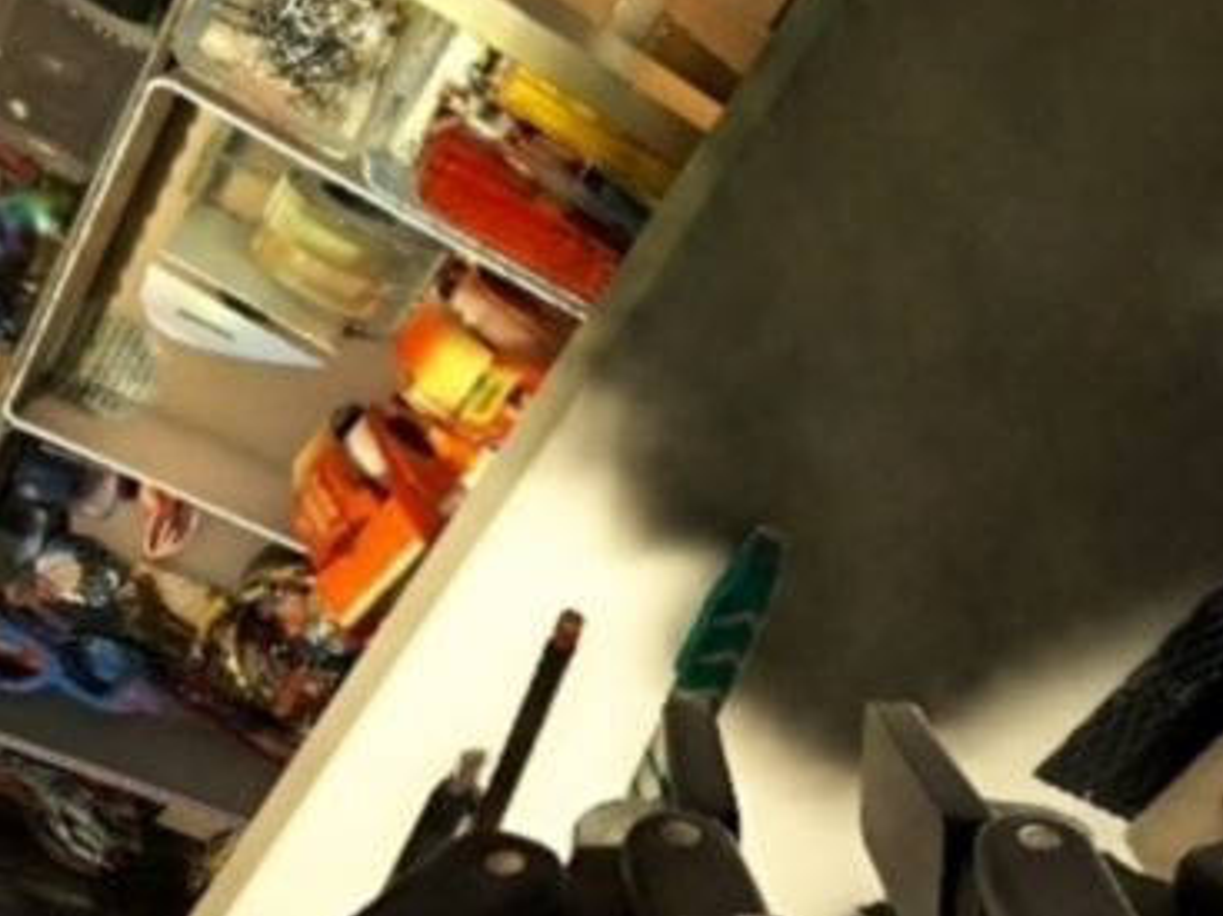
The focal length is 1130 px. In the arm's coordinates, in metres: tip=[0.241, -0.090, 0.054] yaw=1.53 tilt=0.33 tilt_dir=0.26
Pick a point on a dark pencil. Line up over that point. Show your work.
Dark pencil: pixel (538, 711)
Spot straight below the gripper: (646, 373)
Offset right in the image ≈ -0.029 m
Offset up in the image ≈ -0.101 m
Image right, in the arm's axes = (cos(yaw), sin(yaw)) = (cos(1.53), sin(1.53)) = (0.041, 0.999)
Image up, in the arm's axes = (-sin(yaw), cos(yaw)) = (-0.999, 0.041)
Move = offset right × image right + offset up × image up = -0.029 × (0.041, 0.999) + (-0.101) × (-0.999, 0.041) = (0.100, -0.033) m
Target = tip + move = (0.241, -0.090) + (0.100, -0.033) = (0.341, -0.123) m
Distance to move = √(0.100² + (-0.033)²) = 0.105 m
Lined up before the move (within 0.02 m)? 0.105 ≥ 0.02, so no
